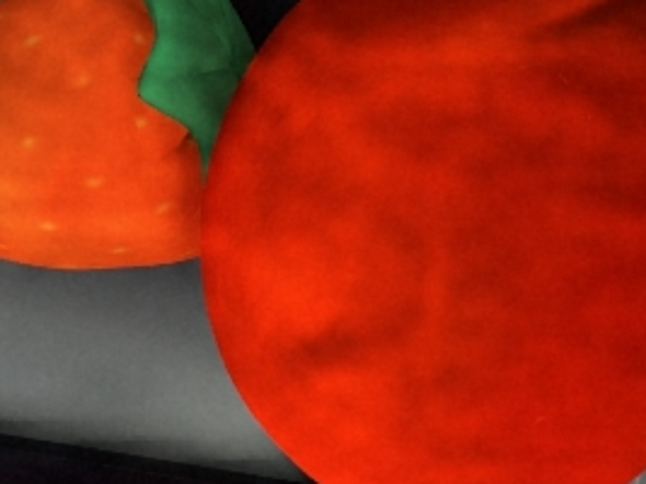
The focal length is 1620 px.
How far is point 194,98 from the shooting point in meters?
0.229

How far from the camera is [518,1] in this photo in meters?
0.208

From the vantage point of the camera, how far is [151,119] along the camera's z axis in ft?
0.745

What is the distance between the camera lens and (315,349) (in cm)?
20.1

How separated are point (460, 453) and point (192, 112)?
63 millimetres

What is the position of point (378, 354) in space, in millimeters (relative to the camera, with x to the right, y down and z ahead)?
(7, 14, 197)

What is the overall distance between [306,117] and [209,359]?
91 millimetres

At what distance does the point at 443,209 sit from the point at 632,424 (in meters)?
0.041

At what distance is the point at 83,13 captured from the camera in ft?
0.746

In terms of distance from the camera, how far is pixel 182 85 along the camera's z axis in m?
0.228

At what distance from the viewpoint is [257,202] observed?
0.673ft

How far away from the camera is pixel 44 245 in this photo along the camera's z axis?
0.240 m

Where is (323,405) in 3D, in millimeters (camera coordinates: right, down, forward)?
(0, 21, 205)
